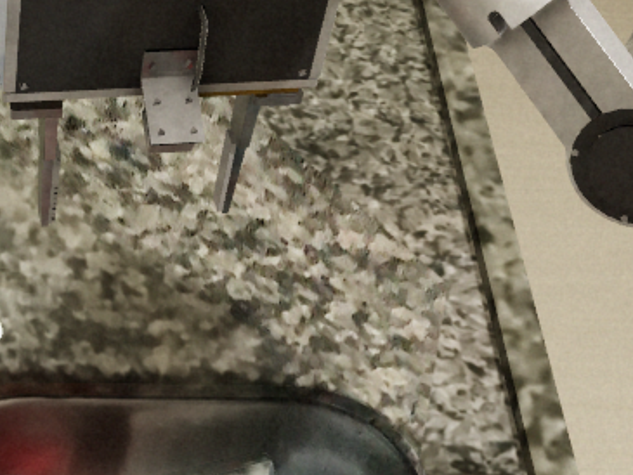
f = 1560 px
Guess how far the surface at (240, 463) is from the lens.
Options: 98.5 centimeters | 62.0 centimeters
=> 98.5 centimeters
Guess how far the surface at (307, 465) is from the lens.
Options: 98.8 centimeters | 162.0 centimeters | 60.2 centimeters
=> 98.8 centimeters
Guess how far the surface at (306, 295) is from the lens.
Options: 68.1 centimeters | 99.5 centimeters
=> 99.5 centimeters
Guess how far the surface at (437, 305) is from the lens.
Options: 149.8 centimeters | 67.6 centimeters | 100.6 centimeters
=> 100.6 centimeters
